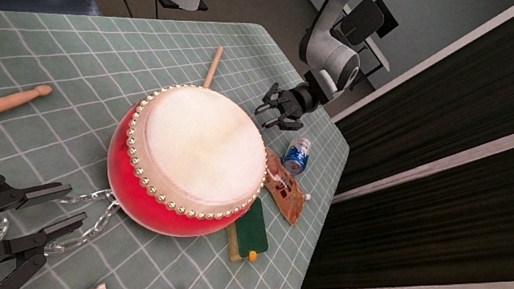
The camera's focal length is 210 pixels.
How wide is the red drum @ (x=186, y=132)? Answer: Approx. 20.7 cm
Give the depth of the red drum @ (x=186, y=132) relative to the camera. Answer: Approx. 29.5 cm
